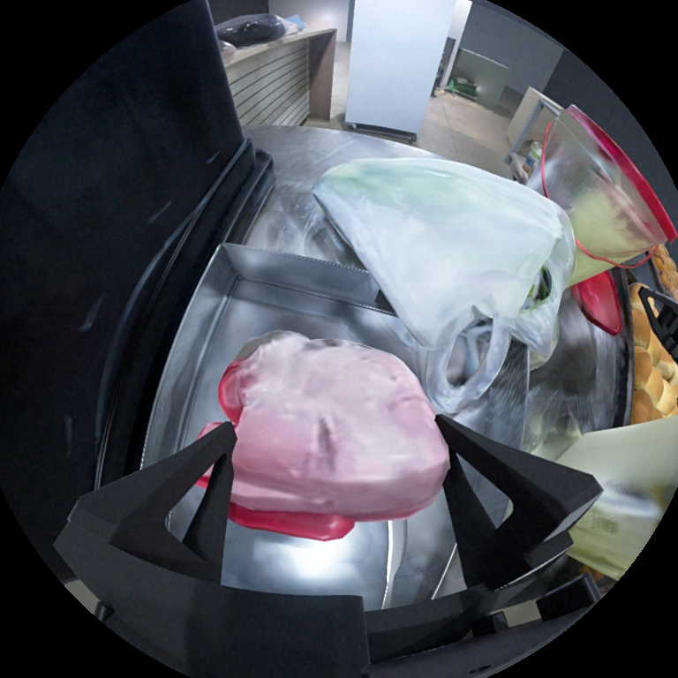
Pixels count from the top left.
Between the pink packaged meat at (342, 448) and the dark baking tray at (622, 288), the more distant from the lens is the dark baking tray.
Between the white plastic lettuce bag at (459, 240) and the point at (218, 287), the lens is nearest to the white plastic lettuce bag at (459, 240).
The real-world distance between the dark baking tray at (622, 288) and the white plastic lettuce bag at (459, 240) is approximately 51.5 cm.
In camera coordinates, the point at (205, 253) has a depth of 23.0 cm.
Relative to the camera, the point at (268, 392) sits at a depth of 13.7 cm.
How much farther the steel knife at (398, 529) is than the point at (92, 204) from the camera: 9.9 cm.
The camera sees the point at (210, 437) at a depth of 8.3 cm.
